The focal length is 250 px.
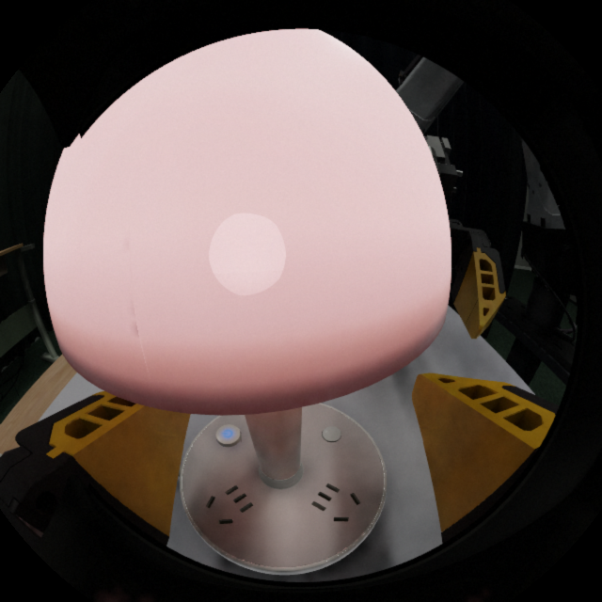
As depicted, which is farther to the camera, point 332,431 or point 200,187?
point 332,431

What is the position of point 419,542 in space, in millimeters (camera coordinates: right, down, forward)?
(66, 136, 83)

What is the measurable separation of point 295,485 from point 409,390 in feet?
0.457

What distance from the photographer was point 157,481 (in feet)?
0.198

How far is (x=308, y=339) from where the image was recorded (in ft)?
0.065

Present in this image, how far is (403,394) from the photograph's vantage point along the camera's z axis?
19.8 centimetres

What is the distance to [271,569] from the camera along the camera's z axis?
0.063m

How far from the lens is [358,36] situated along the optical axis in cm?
84.8

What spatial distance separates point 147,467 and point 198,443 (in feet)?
0.248

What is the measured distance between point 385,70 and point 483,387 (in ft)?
5.569

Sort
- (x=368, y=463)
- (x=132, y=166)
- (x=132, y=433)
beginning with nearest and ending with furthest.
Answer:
1. (x=132, y=166)
2. (x=132, y=433)
3. (x=368, y=463)

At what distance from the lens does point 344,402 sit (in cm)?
19.4

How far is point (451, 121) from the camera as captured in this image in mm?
1094

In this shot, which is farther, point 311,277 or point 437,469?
point 437,469

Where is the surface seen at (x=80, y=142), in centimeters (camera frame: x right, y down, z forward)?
(-2.4, -1.7, 1.6)

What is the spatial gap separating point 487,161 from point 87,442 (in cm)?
203.1

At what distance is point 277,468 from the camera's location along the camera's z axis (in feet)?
0.308
